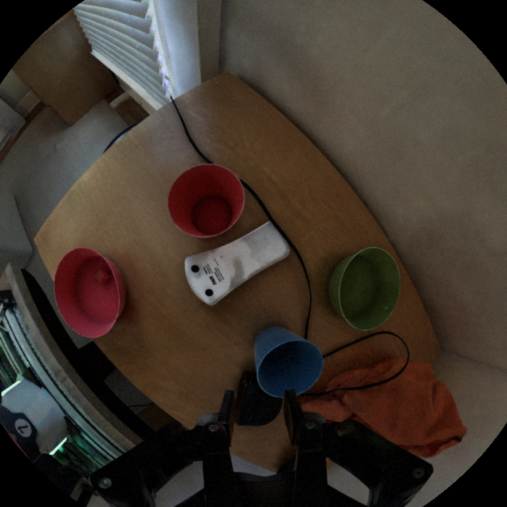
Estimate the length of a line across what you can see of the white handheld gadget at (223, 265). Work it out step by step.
Physical size: about 12.5 cm
Edges: (190, 287), (277, 230)
Size in the image = sqrt((277 - 190)^2 + (287 - 230)^2) = 104 px
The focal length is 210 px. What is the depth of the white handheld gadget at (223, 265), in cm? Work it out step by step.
Depth = focal length * physical size / size in the image = 210 * 12.5 / 104 = 25.2 cm
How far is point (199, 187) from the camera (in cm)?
24.3
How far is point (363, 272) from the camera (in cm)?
30.7
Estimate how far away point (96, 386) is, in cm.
31.3
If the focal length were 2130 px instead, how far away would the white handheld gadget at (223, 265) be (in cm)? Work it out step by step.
Depth = focal length * physical size / size in the image = 2130 * 12.5 / 104 = 256.0 cm
